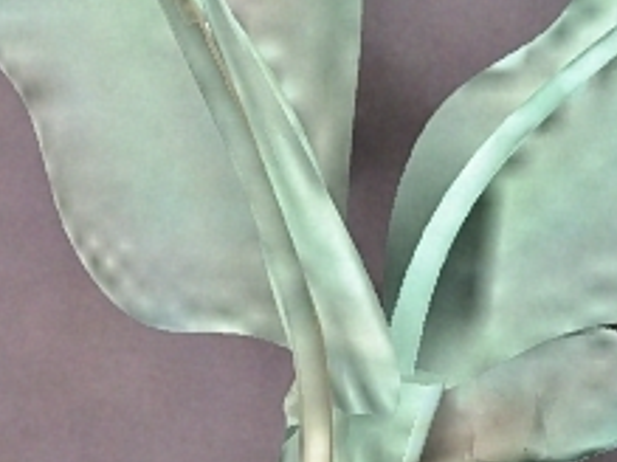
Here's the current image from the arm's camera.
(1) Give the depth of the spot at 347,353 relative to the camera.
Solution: approx. 7.0cm
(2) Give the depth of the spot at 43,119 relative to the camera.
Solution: approx. 10.1cm
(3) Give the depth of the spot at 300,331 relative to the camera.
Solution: approx. 6.9cm
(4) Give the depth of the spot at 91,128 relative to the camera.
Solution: approx. 9.7cm
